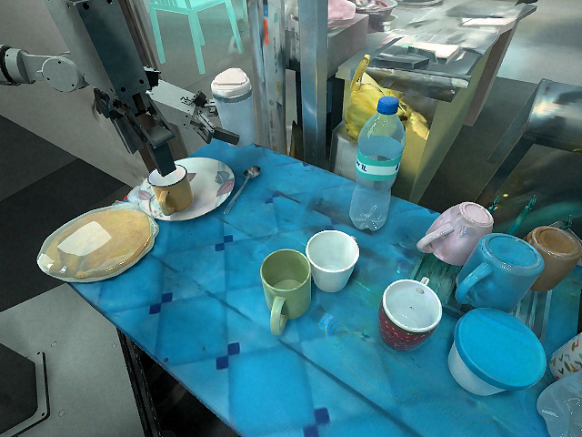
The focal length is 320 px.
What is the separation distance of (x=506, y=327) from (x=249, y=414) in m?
0.372

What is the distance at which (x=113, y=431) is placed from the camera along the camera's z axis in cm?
68.4

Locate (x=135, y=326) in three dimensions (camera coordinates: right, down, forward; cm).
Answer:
(-27.0, 18.7, 55.1)

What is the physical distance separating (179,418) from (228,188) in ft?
2.690

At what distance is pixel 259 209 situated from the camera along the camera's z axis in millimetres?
734

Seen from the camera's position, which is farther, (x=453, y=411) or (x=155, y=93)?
(x=155, y=93)

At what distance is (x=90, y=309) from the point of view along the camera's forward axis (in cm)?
89.0

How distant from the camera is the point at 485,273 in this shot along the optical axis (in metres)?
0.416

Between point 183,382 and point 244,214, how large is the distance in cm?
35.9

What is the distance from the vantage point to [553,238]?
44.6 centimetres

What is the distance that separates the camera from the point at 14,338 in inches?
33.13

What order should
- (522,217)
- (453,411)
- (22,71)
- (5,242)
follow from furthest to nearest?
1. (5,242)
2. (22,71)
3. (522,217)
4. (453,411)

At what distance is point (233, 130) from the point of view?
73.3 cm

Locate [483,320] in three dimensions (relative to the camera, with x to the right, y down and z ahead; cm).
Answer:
(26.1, 13.9, 43.1)

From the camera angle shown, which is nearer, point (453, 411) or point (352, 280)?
point (453, 411)

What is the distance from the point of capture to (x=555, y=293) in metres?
0.555

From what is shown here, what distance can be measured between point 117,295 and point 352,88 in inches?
27.13
